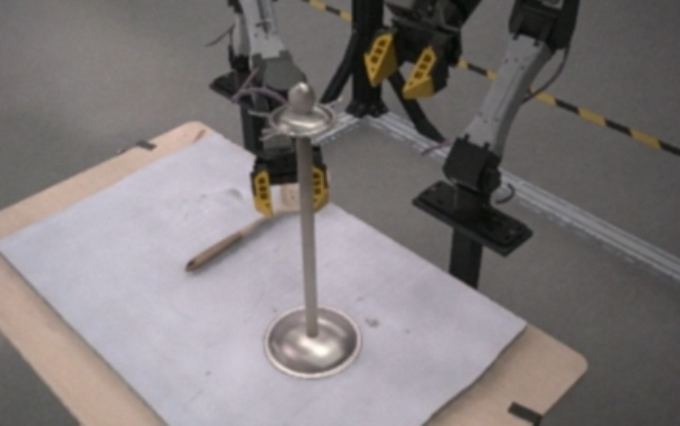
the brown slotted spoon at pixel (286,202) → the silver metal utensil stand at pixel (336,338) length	0.36 m
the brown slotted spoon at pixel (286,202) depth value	1.43 m
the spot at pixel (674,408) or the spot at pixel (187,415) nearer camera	the spot at pixel (187,415)
